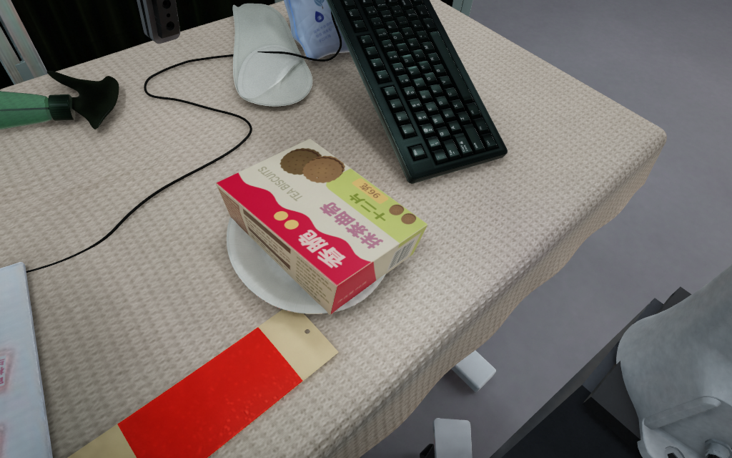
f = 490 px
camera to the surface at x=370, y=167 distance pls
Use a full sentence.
In camera coordinates, the surface at x=370, y=167 has a depth of 23.7in.

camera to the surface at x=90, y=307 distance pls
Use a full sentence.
In camera coordinates, the surface at x=90, y=307 has a depth of 18.2in.

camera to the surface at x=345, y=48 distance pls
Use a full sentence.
In camera coordinates, the surface at x=345, y=48 has a depth of 27.9in.

